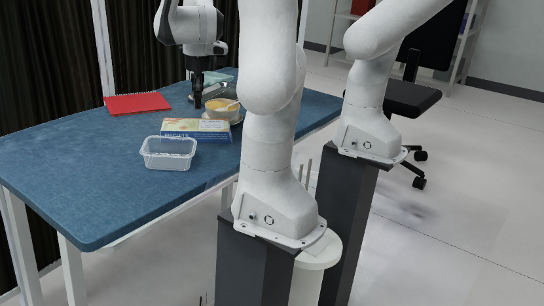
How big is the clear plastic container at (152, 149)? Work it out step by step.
Physical size ≈ 14.6 cm
Edge pixels: (139, 151), (194, 154)
Size in the image = √((194 - 139)² + (154 - 151)²) = 55 px
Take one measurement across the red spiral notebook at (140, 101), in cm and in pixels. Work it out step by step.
Physical size ≈ 21.3 cm
Edge pixels: (106, 106), (165, 99)
Size in the image = √((165 - 106)² + (106 - 99)²) = 59 px
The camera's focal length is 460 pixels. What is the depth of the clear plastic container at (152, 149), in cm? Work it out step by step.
Distance from the camera = focal length × physical size / size in the image = 460 × 14.6 / 55 = 122.1 cm
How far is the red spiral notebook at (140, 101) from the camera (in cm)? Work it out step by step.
Distance from the camera = focal length × physical size / size in the image = 460 × 21.3 / 59 = 166.1 cm
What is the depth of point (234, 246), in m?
1.063
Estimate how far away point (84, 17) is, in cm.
159.3
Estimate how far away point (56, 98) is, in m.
1.585
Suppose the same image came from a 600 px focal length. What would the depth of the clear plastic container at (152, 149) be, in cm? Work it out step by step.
Distance from the camera = focal length × physical size / size in the image = 600 × 14.6 / 55 = 159.3 cm
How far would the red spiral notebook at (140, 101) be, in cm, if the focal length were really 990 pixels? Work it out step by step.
Distance from the camera = focal length × physical size / size in the image = 990 × 21.3 / 59 = 357.4 cm
